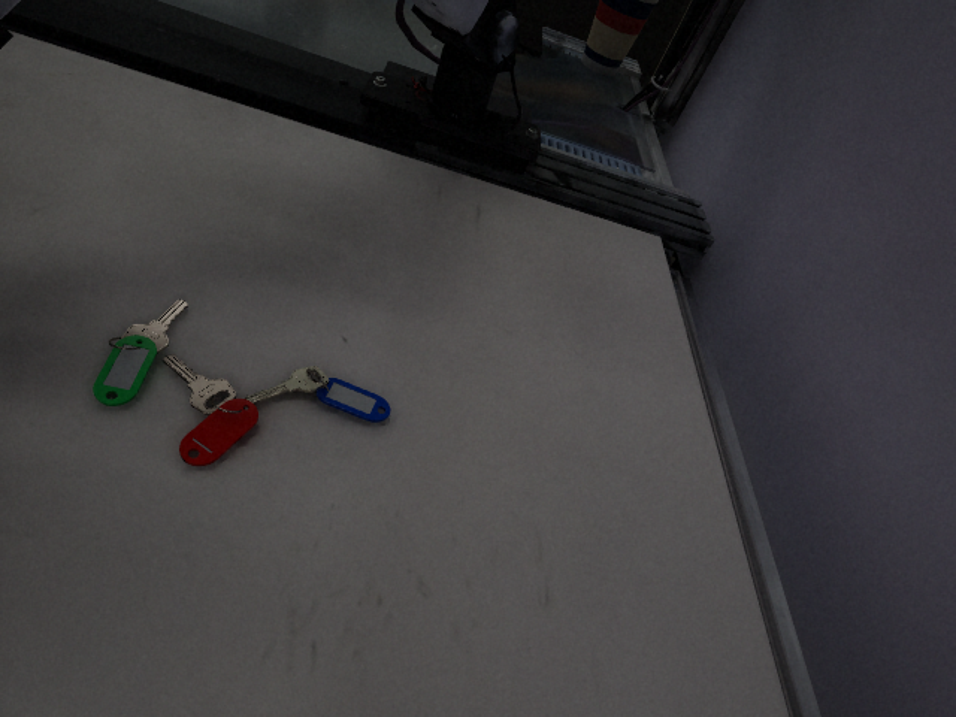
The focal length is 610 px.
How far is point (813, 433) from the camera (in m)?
0.481
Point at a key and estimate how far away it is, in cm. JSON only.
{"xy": [202, 398], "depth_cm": 35.6}
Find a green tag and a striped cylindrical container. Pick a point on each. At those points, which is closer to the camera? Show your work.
Green tag: pixel (136, 363), depth ≈ 35.5 cm
Striped cylindrical container: pixel (611, 24), depth ≈ 92.0 cm
Comparison: 35.5 < 92.0
Closer: green tag
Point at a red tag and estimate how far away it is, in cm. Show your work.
Pixel: (226, 424)
Edge pixels: (184, 461), (253, 403)
Apparent size = √((253 − 184)² + (461 − 403)²) = 90 px
Actual size ≈ 4.9 cm
Depth = focal length × actual size / apparent size = 610 × 4.9 / 90 = 33.2 cm
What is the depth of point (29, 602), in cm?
26.6
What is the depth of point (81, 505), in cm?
29.9
